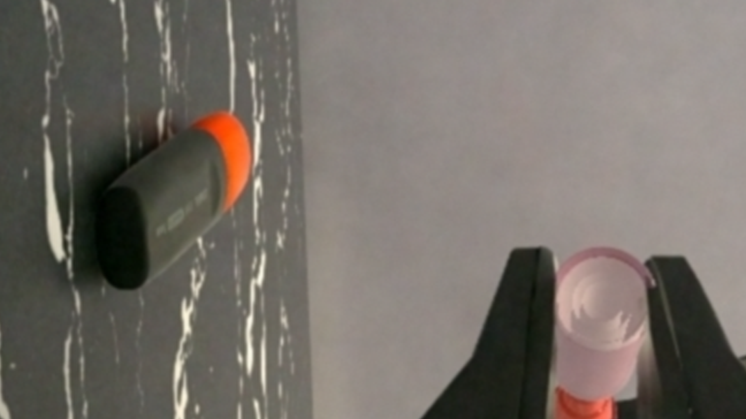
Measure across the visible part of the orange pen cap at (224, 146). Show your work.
Physical span ≈ 2.3 cm
Edges: (211, 115), (242, 187)
Span in the image = √((242 - 211)² + (187 - 115)²) = 78 px
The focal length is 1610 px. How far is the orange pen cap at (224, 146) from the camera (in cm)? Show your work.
Depth = focal length × physical span / span in the image = 1610 × 2.3 / 78 = 47.5 cm
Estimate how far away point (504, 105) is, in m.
0.715
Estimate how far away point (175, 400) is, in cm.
44.3
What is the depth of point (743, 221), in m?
0.724
